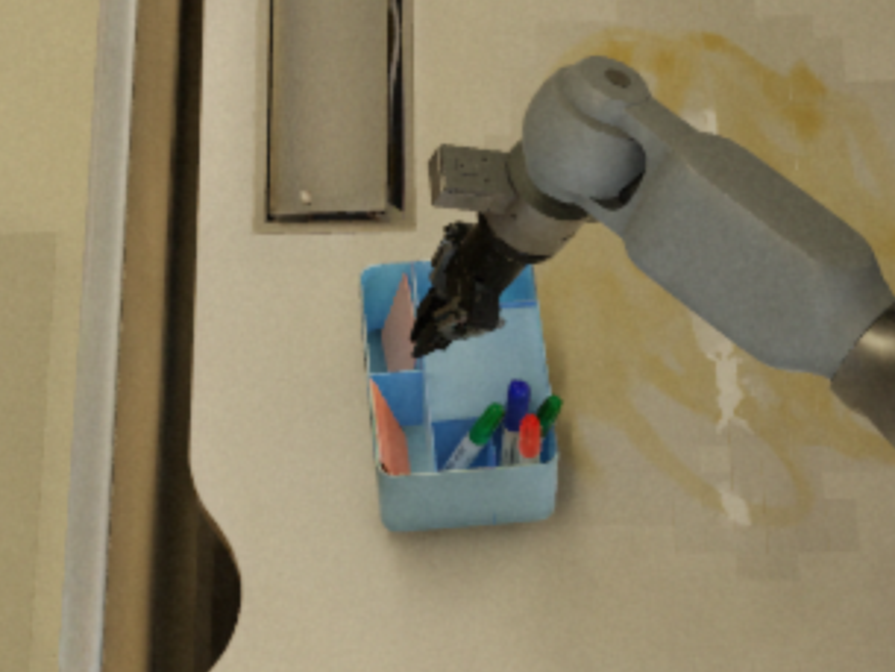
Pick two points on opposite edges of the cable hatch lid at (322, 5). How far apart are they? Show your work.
Physical size ≈ 10.3 cm
Opposite edges: (273, 5), (386, 6)
Apparent size = sqrt((386 - 273)^2 + (6 - 5)^2) = 113 px
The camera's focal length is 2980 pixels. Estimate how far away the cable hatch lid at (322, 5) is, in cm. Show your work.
Depth = focal length * physical size / apparent size = 2980 * 10.3 / 113 = 271.6 cm
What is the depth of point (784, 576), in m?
2.360
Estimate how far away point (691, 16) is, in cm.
264.3
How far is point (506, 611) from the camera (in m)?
2.374
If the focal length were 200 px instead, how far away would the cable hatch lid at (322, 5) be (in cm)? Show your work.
Depth = focal length * physical size / apparent size = 200 * 10.3 / 113 = 18.2 cm
